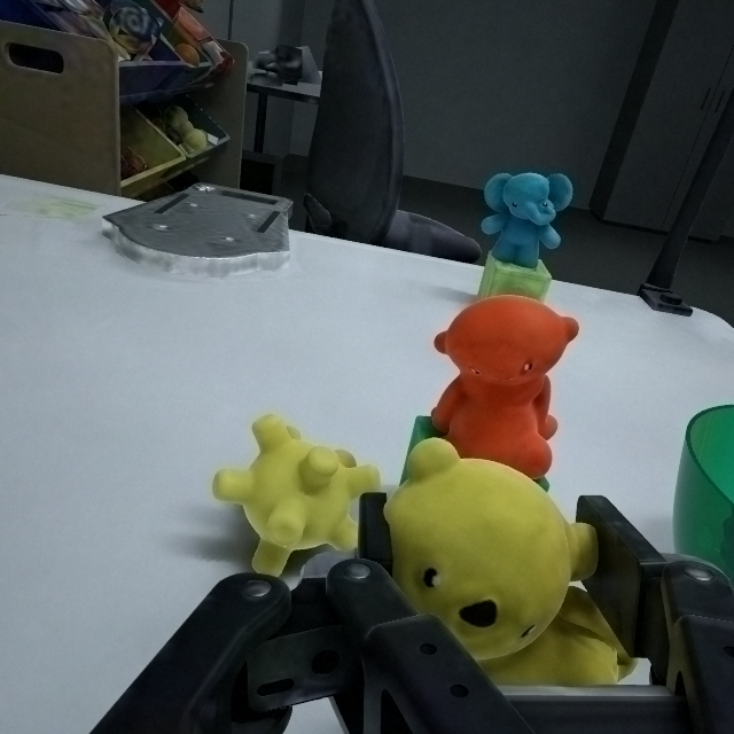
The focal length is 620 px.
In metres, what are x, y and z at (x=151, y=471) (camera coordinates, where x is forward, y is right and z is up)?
(0.334, -0.115, -0.056)

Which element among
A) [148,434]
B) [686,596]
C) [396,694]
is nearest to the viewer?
[396,694]

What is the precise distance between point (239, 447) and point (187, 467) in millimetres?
34

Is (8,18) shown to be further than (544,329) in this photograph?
Yes

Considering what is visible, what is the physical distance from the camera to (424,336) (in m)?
0.549

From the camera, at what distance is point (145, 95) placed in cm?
134.7

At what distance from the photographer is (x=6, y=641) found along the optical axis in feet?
0.774

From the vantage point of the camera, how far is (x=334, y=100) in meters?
1.577

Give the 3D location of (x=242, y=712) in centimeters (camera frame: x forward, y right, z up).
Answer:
(11.1, -2.2, -6.2)

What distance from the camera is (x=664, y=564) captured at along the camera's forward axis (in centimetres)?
12.6

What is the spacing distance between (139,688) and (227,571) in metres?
0.205

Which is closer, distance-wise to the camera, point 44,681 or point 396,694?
point 396,694

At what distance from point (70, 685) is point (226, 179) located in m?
1.841

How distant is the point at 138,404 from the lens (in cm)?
38.6

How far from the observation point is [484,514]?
0.434 feet

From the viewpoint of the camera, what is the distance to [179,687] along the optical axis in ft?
0.284

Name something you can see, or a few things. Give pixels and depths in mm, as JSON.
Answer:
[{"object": "gray plate", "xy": [181, 223], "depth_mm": 653}, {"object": "blue elephant toy", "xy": [528, 196], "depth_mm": 557}, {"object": "orange toy", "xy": [504, 357], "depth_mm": 264}, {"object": "yellow spiky toy", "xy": [304, 498], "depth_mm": 265}]

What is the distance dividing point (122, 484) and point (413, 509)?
230mm
